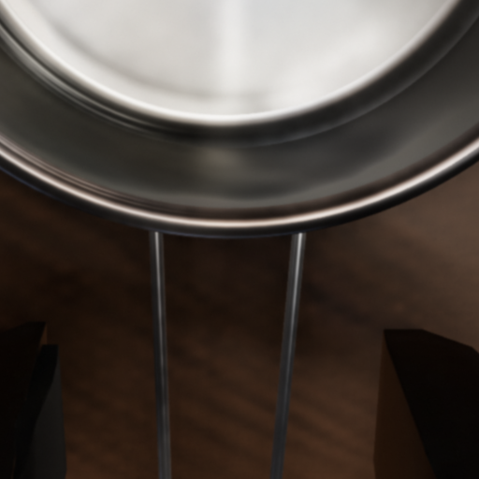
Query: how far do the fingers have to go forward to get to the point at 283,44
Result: 23 millimeters.
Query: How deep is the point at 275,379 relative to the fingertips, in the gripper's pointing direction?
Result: 25 millimeters.
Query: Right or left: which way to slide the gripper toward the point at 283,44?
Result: Right.
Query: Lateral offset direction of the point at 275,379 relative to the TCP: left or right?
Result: Right.
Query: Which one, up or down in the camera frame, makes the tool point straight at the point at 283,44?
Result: Up.
